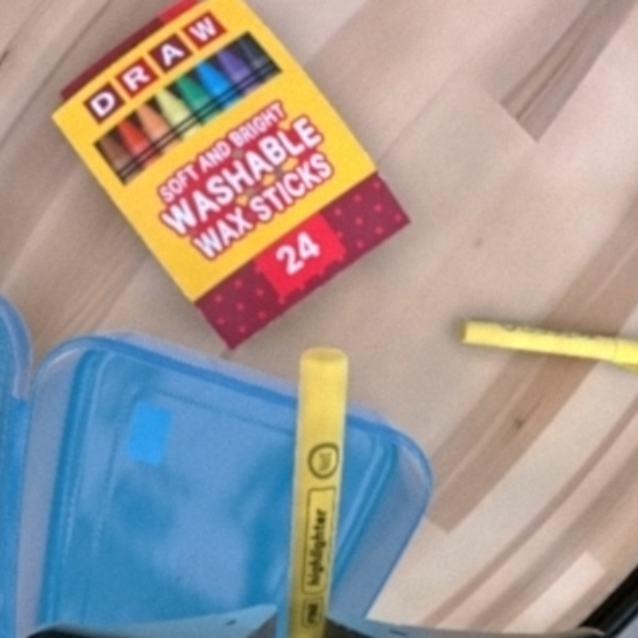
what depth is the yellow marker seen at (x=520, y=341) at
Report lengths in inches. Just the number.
7.2

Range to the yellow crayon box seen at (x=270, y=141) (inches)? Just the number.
5.5

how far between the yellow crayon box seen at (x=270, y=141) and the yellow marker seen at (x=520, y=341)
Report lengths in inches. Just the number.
4.8

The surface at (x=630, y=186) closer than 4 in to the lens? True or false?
false

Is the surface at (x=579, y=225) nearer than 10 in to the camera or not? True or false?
true

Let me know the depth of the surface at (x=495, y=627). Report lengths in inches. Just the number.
8.8

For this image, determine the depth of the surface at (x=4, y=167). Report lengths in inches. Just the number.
6.1

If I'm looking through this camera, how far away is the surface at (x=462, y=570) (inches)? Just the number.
8.3

